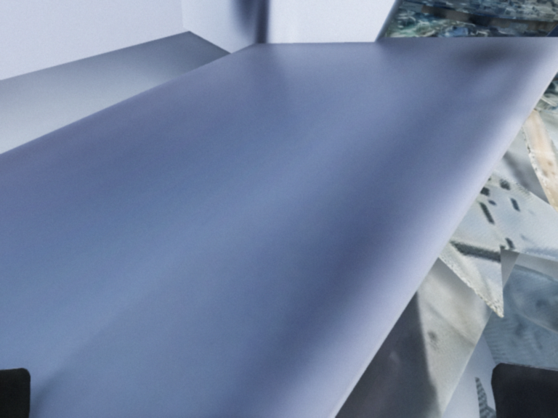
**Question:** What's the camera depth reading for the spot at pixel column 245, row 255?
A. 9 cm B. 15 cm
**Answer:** A

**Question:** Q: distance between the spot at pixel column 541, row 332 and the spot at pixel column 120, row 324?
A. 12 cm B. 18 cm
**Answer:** B

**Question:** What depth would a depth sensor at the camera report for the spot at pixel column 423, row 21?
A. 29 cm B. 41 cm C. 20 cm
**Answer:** A

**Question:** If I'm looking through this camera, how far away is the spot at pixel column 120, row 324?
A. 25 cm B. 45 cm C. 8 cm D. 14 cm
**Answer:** C

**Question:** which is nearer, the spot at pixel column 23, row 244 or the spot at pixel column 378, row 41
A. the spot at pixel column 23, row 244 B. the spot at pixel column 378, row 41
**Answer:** A

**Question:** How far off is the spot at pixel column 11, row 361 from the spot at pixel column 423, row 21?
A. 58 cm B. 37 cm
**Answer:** B

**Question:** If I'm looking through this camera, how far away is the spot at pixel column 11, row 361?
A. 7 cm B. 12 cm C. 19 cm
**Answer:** A

